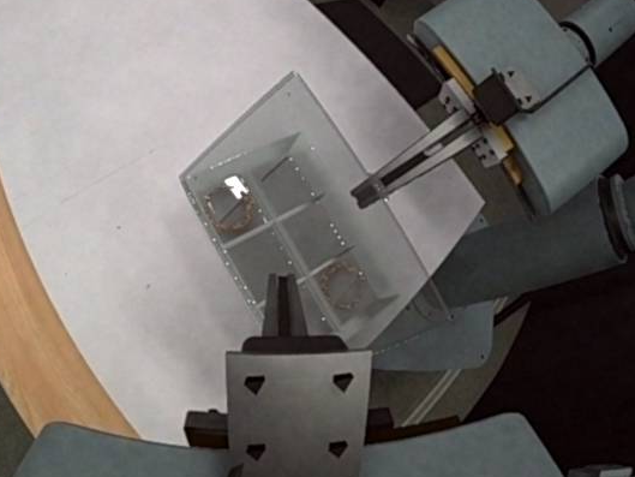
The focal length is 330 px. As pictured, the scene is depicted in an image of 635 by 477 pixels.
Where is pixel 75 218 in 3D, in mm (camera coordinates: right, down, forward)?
(-214, -12, 238)

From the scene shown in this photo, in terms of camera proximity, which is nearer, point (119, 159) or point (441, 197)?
point (119, 159)

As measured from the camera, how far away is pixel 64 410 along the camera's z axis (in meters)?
0.21

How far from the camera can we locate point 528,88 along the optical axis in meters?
0.16

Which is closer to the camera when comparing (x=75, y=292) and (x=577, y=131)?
(x=577, y=131)

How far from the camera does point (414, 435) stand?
0.268 ft

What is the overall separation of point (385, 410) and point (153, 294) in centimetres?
22.8

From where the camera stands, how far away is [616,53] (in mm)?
959

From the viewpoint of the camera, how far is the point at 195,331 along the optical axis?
261mm

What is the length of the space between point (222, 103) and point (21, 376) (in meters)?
0.35

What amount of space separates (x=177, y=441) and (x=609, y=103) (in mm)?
404

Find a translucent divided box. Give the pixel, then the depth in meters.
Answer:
(363, 268), 0.199 meters

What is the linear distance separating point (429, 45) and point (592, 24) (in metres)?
0.13

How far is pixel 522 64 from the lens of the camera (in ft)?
0.52

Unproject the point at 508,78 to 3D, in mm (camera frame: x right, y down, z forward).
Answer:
(118, -90, 161)

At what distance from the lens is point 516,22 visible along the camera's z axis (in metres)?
0.15

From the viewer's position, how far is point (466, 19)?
0.16 meters
